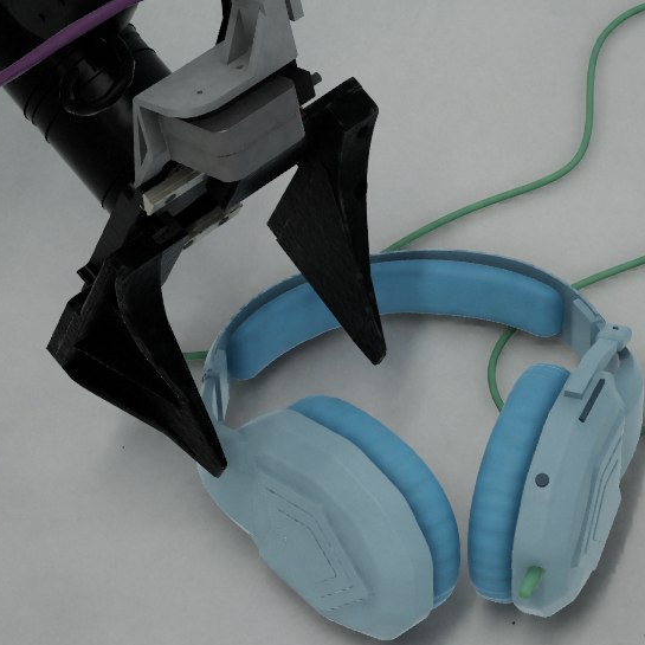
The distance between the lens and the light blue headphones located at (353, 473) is 46.9 in.
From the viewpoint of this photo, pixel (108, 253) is 47.3 in away.
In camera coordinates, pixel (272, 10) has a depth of 43.7 in.
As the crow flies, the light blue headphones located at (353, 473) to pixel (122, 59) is 7.5 in.
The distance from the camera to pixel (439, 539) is 47.2 in.
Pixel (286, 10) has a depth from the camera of 43.9 in.
